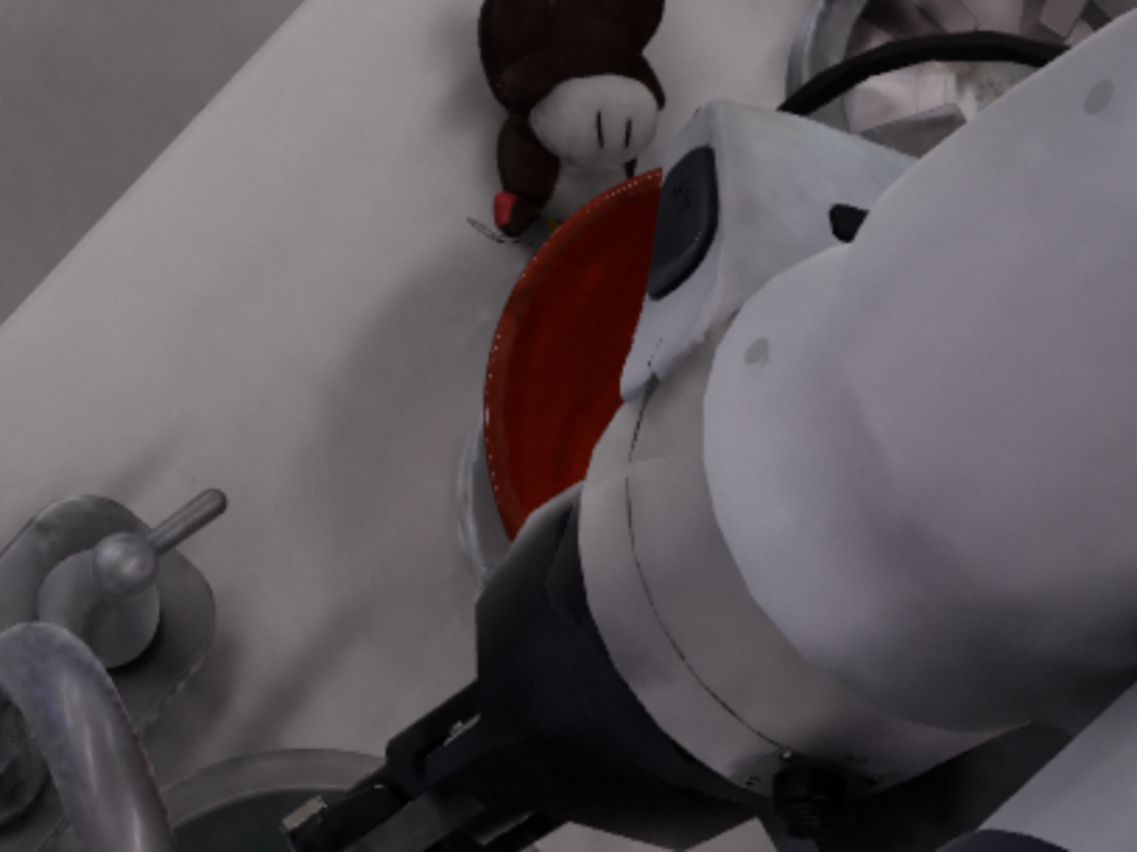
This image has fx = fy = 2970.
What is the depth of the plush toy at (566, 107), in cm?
85.9
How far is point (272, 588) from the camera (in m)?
0.792
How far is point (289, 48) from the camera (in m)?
0.840
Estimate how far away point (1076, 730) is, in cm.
48.5
